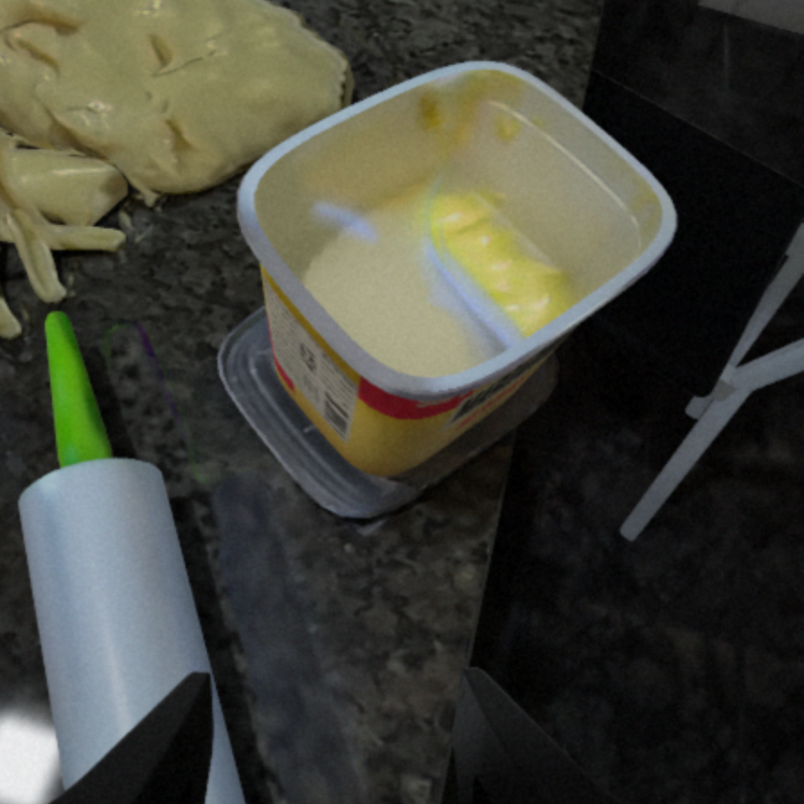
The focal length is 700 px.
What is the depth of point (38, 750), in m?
0.228
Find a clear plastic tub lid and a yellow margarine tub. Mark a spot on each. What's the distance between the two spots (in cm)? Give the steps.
Clear plastic tub lid: at (252, 337), depth ~ 30.6 cm
Yellow margarine tub: at (362, 229), depth ~ 27.8 cm
Difference across the image ~ 6.1 cm
Depth difference = 30.6 - 27.8 = 2.8 cm
Straight-line distance = sqrt(difference across the image**2 + depth difference**2) = sqrt(6.1**2 + 2.8**2) = 6.7 cm
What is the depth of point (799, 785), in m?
0.936
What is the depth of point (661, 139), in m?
0.882
